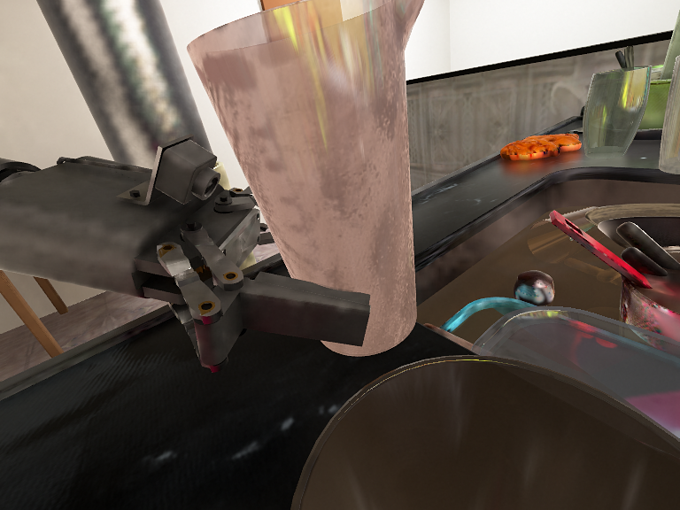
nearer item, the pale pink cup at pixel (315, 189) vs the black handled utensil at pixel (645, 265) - The pale pink cup.
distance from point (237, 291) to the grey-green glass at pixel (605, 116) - 0.60m.
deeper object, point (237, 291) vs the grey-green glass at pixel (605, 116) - The grey-green glass at pixel (605, 116).
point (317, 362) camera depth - 0.23m.
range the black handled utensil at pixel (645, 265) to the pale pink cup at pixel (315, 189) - 0.33m.
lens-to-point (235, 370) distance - 0.24m.
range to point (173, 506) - 0.16m.
